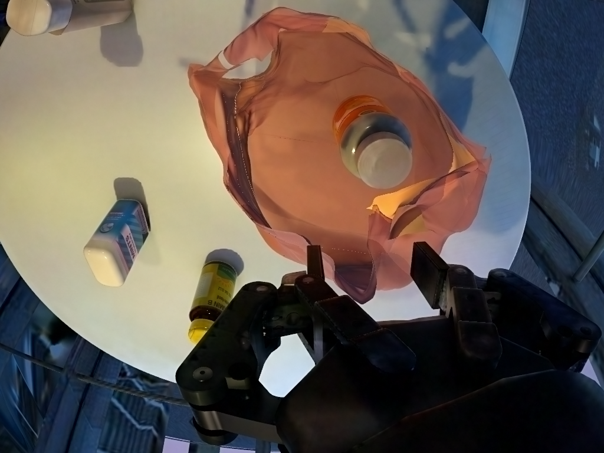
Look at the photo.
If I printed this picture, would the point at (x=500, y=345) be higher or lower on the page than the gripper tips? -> lower
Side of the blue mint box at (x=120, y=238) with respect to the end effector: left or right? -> left
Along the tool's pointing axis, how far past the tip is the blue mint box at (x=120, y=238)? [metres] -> around 0.113 metres
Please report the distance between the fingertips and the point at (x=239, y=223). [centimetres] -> around 22.2 centimetres
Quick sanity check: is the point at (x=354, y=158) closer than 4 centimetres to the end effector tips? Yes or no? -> no
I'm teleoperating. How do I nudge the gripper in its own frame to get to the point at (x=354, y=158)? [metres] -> 0.002 metres right, 0.047 metres up and 0.071 metres forward
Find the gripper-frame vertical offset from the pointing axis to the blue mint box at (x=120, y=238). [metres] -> 0.032 metres down
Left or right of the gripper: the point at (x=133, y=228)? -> left
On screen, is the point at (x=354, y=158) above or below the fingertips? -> above
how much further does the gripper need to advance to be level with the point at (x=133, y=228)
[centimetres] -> around 14.3 centimetres
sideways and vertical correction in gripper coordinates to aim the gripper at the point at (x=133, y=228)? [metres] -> 0.227 metres left and 0.031 metres down
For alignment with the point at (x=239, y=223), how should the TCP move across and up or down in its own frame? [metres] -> 0.110 metres left and 0.040 metres down
